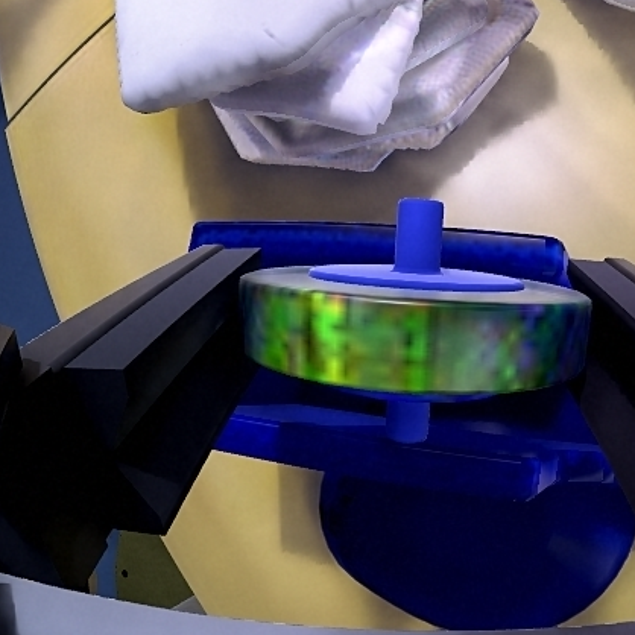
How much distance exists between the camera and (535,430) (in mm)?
178

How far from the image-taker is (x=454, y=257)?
12.7 cm

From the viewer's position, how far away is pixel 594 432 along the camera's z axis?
72mm

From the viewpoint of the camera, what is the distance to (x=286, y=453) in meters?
0.136

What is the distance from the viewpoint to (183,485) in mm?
65

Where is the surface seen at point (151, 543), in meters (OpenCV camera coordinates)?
(-0.253, 0.317, 0.711)

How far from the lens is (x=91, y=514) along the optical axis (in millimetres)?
55

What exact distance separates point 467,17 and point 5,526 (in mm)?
215

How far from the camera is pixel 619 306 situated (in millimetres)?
66

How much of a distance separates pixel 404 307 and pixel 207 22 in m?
0.164

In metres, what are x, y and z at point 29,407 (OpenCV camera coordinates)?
(-0.028, 0.008, 0.046)

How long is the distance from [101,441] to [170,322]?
0.016m

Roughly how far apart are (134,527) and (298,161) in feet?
0.692

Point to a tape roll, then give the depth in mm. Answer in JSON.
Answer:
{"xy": [435, 315], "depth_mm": 63}

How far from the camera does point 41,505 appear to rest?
1.83 inches
